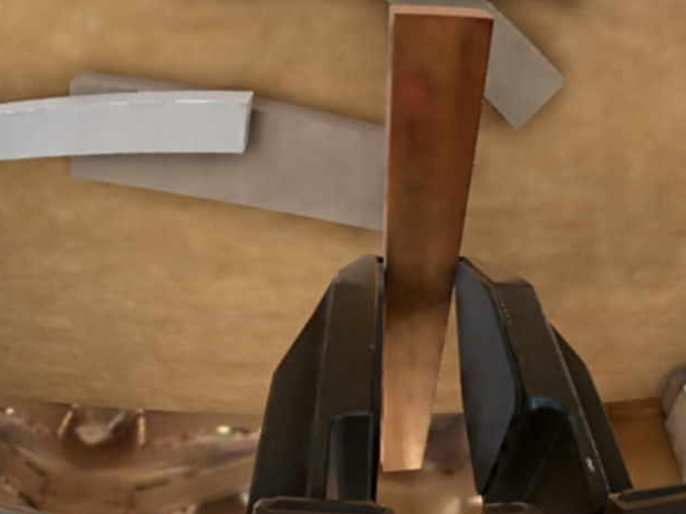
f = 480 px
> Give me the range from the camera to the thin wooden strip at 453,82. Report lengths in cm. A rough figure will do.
~7 cm.
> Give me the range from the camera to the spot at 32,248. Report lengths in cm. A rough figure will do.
~20 cm.
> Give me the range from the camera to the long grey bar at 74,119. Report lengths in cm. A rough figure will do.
~14 cm.
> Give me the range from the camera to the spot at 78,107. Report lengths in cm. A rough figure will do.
~14 cm.
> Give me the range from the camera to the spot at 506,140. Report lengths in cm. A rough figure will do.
~16 cm.
